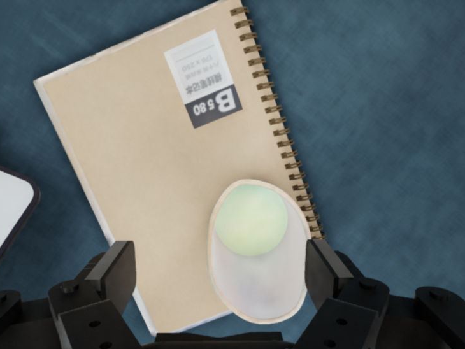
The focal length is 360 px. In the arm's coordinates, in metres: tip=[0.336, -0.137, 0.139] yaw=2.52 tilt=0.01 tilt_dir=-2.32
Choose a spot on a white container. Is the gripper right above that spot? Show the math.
White container: at (266, 232)
Going straight down, the gripper lands at: (221, 201)
Error right in the picture ≈ 0.033 m
Error up in the picture ≈ -0.024 m
Picture right, in the arm's axes = (cos(yaw), sin(yaw)) = (cos(2.52), sin(2.52)) = (-0.813, 0.582)
Picture up, in the arm's axes = (-sin(yaw), cos(yaw)) = (-0.582, -0.813)
Move = error right * picture right + error up * picture up = 0.033 * (-0.813, 0.582) + (-0.024) * (-0.582, -0.813) = (-0.013, 0.039) m
Goal = tip + move = (0.336, -0.137) + (-0.013, 0.039) = (0.323, -0.098) m
Distance to move = sqrt((-0.013)^2 + 0.039^2) = 0.041 m
Lined up (within 0.02 m)? 0.041 >= 0.02, so no
